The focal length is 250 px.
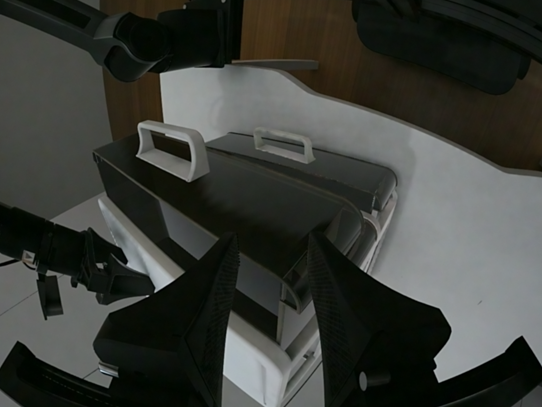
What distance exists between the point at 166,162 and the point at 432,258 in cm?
38.8

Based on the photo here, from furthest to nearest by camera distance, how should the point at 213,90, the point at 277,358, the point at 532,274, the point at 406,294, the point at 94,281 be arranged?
1. the point at 213,90
2. the point at 406,294
3. the point at 532,274
4. the point at 94,281
5. the point at 277,358

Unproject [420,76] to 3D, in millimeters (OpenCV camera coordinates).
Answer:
(587, -492, 759)

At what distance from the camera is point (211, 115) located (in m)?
0.502

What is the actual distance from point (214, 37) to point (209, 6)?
71 millimetres

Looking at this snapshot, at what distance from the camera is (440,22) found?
0.493 meters

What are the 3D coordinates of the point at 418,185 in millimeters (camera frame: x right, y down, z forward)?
(203, -24, 302)

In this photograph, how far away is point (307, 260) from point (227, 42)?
0.347 metres

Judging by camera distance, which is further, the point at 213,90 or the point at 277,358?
the point at 213,90

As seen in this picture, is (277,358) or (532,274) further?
(532,274)

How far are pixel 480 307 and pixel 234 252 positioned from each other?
0.444 metres

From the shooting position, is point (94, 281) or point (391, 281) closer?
point (94, 281)

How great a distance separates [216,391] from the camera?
0.200ft

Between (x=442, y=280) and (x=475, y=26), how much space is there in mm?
364

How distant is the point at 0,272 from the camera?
55.7cm

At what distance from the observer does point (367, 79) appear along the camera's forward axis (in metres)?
0.905

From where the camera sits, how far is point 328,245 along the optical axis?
0.294ft

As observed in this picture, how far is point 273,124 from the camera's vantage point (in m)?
0.413

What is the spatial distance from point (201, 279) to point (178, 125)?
61.5 centimetres

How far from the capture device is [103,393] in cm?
4.2

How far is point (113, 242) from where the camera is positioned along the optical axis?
2.667 feet

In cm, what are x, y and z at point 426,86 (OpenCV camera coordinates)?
(60.9, -45.3, 76.5)

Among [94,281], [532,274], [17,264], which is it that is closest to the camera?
[94,281]
